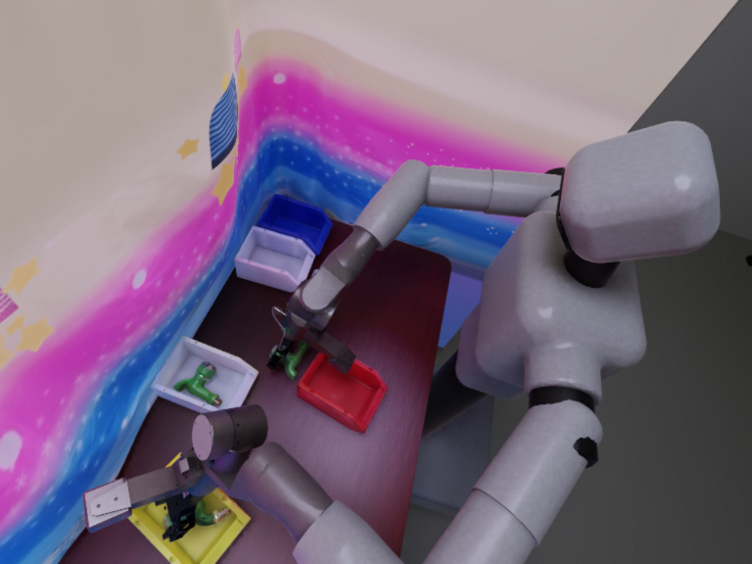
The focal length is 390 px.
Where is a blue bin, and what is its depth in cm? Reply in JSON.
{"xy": [281, 210], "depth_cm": 115.6}
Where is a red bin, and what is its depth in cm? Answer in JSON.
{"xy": [335, 400], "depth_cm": 91.8}
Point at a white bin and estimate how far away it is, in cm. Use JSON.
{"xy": [271, 251], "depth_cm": 110.5}
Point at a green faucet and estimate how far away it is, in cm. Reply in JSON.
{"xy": [211, 399], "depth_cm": 84.3}
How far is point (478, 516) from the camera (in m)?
0.44
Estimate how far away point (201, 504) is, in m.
0.74
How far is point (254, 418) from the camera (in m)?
0.54
